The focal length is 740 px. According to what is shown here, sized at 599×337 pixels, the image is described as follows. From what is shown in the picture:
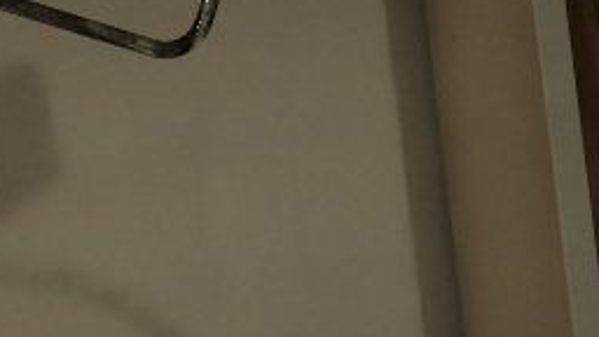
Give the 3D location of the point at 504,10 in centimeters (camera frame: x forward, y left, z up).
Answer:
(27.1, -7.1, 5.6)

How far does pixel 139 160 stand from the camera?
0.30 metres

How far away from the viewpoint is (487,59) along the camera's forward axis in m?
0.29

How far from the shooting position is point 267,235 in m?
0.32

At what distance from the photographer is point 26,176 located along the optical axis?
0.28 m

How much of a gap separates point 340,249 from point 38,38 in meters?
0.15

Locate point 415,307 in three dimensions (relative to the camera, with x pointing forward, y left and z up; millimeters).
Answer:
(336, -47, -57)

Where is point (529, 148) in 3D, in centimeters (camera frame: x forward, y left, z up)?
(27.2, -7.8, 0.8)

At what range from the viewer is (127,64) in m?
0.29

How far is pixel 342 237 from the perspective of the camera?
324 mm

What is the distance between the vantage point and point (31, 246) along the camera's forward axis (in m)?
0.29

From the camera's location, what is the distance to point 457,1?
30.0 centimetres

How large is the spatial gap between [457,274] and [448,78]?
0.279 feet

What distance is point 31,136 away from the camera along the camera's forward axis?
0.930ft
